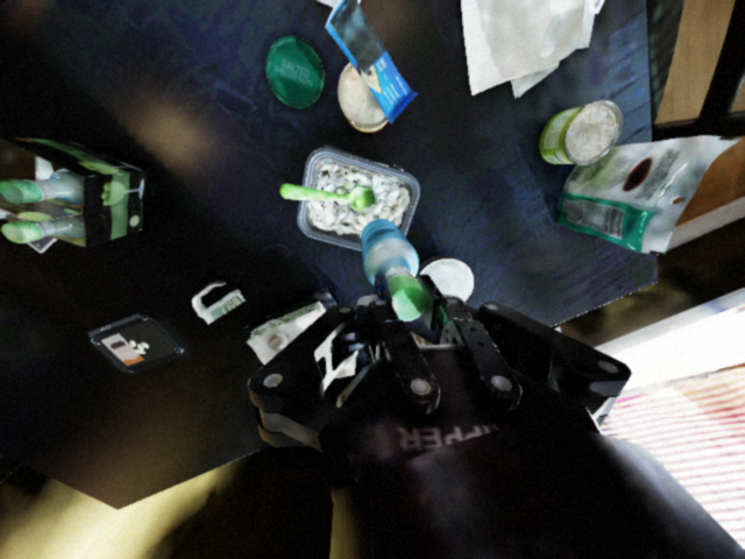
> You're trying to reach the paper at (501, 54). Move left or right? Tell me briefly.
Right for the paper at (501, 54).
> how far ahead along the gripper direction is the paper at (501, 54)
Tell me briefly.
Close to 314 mm.
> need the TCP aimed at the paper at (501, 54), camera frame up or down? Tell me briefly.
Go up to aim at the paper at (501, 54).
